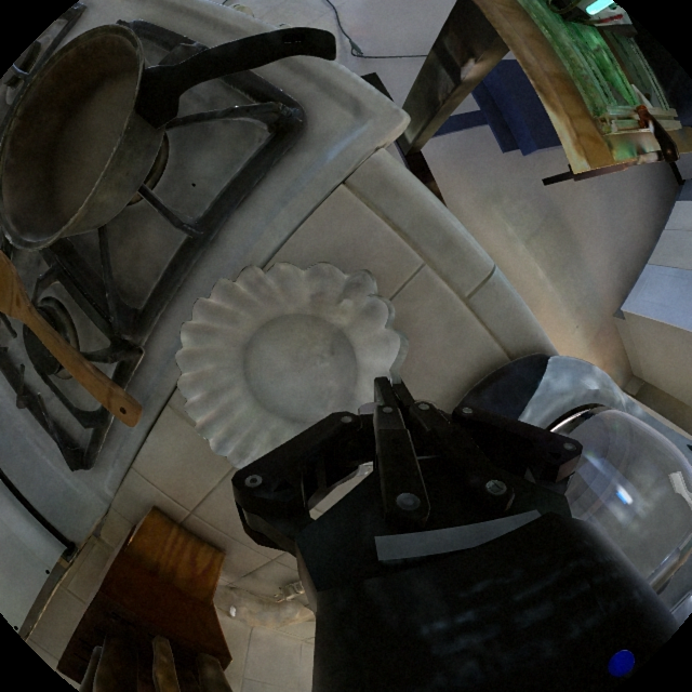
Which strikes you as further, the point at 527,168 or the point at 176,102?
the point at 527,168

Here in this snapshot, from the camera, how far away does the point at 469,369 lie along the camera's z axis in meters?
0.225

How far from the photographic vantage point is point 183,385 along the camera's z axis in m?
0.169

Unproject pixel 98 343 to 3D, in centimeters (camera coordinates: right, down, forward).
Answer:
(-26.7, -0.3, 24.9)

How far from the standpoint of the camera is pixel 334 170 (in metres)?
0.180

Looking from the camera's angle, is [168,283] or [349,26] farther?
[349,26]

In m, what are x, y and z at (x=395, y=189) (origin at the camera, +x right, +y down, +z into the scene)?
(0.034, -0.107, 0.185)

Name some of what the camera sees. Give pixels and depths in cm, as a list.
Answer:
- burner grate [248,83]: 15.2 cm
- wooden utensil [124,411]: 20.3 cm

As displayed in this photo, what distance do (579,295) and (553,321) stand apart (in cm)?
21.1

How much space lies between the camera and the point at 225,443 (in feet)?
0.621

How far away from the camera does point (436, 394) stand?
230 mm

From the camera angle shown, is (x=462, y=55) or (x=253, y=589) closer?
(x=253, y=589)

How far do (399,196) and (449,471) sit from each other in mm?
174

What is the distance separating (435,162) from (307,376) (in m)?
1.119

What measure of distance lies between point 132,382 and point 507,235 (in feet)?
4.250

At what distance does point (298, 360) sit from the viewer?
20.9 centimetres

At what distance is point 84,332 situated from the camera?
0.801 feet

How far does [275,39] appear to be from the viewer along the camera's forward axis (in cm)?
8.8
